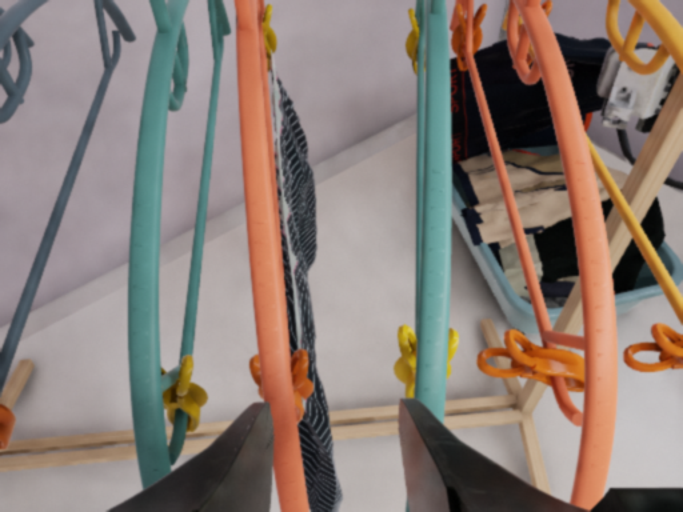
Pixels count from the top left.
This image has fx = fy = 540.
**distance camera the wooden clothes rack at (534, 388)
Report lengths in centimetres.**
About 54.4 centimetres from the camera.

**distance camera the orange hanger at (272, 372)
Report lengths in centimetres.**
About 18.1 centimetres from the camera.

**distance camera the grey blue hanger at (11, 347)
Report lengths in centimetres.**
About 24.0 centimetres from the camera.

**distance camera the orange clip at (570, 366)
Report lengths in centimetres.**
About 21.8 centimetres from the camera.

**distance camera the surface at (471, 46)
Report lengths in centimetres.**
About 39.5 centimetres from the camera.

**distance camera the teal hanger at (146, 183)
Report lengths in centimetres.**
About 19.7 centimetres from the camera.

